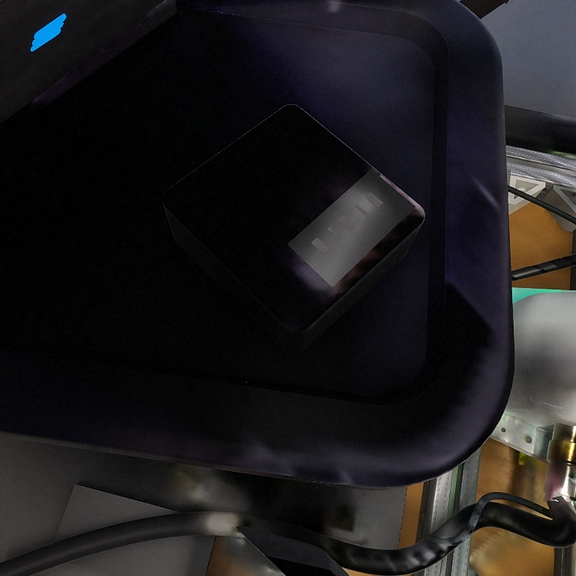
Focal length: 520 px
Q1. between the small black box at (319, 228) and the spot at (114, 541) which is further from camera
Answer in a sentence.
A1. The spot at (114, 541) is further.

Q2. Straight-line distance, the small black box at (319, 228) to the spot at (328, 335), in inches? Answer in a sentence.
A2. My estimate is 2.7 inches.

Q3. Guess how far the spot at (91, 372) is from the lens. Measure in inches. Tell me briefly.
A3. Estimated at 11.2 inches.

Q4. Please report the distance between the lens and the spot at (4, 100). Measure in inches. Tell me briefly.
A4. 11.8 inches from the camera.

Q5. Distance of the spot at (328, 335) from the lens, in inches? Tell me briefly.
A5. Depth: 12.6 inches.

Q6. Find the distance between the spot at (560, 422) and the spot at (235, 337). Measure in inches. Tell me briefly.
A6. approx 10.9 inches

Q7. What depth would a depth sensor at the camera report for the spot at (455, 537), in inches? Answer in a sentence.
A7. Its depth is about 16.0 inches.

Q8. Let me check the distance from the spot at (114, 541) to the spot at (91, 372). Measure in inches. Answer in a sentence.
A8. That's roughly 9.4 inches.

